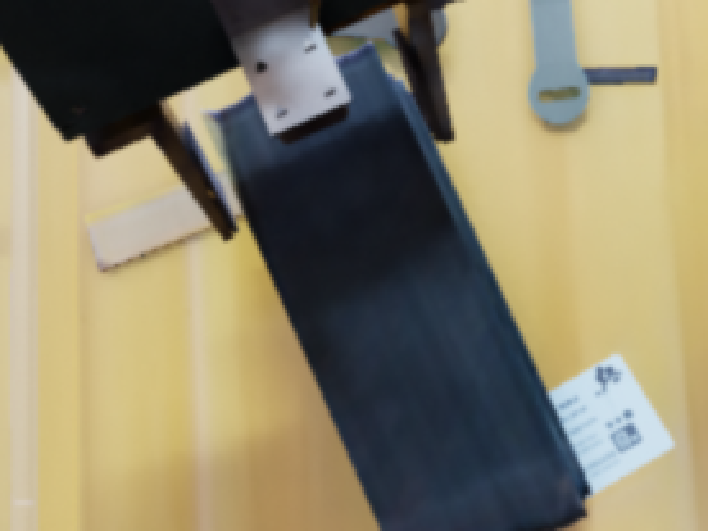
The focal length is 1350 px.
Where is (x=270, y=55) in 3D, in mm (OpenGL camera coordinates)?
(-26, 65, -420)

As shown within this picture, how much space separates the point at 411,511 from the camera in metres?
0.494

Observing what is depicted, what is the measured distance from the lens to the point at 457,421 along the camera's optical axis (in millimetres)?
498

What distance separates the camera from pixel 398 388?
0.502 meters

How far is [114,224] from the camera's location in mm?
633

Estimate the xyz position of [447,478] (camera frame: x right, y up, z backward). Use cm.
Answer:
(3.5, -7.9, -49.5)

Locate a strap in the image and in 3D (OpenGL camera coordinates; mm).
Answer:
(552, 55), at (93, 98, -631)

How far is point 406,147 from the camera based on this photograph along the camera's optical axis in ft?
1.696

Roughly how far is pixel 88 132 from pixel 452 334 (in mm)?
155

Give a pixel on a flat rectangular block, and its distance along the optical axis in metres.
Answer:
[168, 221], 0.632 metres

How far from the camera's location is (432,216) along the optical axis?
51.2cm

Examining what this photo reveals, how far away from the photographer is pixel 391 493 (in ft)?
1.626

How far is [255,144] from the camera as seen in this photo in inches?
20.52
